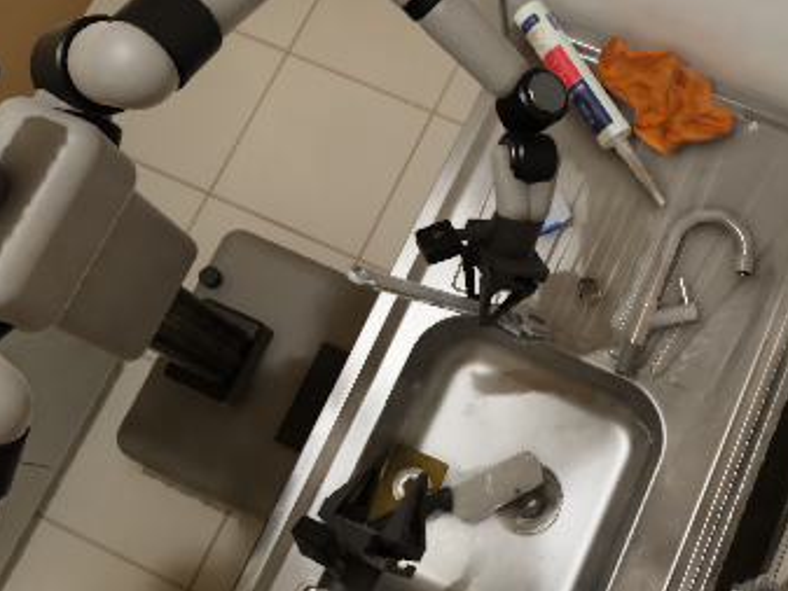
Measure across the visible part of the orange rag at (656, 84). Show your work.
Real size ≈ 16.6 cm
Edges: (626, 42), (696, 140)
Size in the image = sqrt((696 - 626)^2 + (140 - 42)^2) = 120 px
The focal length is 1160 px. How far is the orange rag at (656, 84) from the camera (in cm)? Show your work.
Distance from the camera = focal length * real size / size in the image = 1160 * 16.6 / 120 = 160.5 cm
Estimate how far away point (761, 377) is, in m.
1.445
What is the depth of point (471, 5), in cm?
122.7
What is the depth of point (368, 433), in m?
1.461
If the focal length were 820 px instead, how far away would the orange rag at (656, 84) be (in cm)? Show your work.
Distance from the camera = focal length * real size / size in the image = 820 * 16.6 / 120 = 113.4 cm
